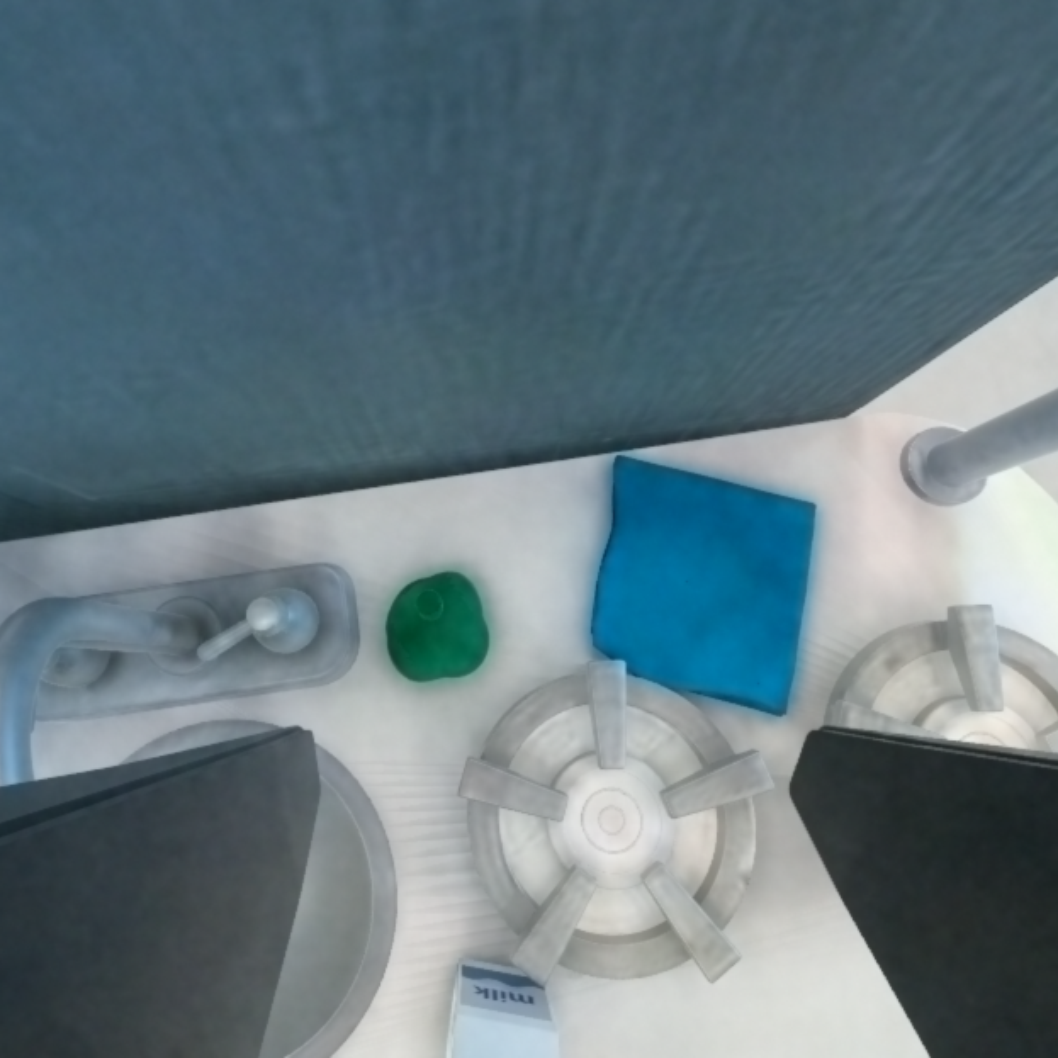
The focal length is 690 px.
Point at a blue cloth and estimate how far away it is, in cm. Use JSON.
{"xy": [732, 635], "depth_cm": 33.1}
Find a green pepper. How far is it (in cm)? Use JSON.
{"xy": [423, 630], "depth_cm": 31.5}
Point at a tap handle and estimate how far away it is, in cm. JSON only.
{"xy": [294, 613], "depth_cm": 30.4}
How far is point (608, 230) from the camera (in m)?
0.185
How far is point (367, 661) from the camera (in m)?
0.341
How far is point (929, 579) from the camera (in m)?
0.343
